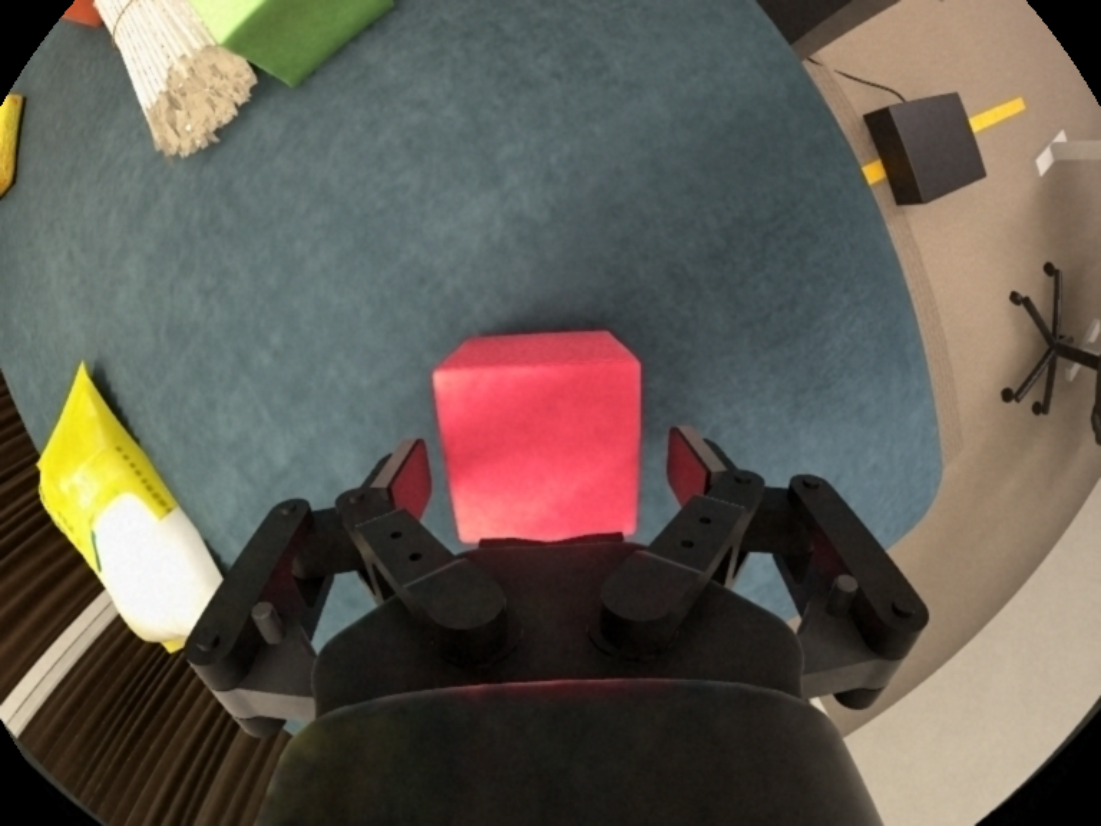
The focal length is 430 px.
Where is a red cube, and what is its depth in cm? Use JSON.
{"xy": [541, 445], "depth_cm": 14.9}
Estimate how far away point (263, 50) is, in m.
0.115
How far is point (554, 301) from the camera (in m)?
0.202
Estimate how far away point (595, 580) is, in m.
0.076
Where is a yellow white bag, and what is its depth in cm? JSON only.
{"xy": [159, 537], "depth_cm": 21.4}
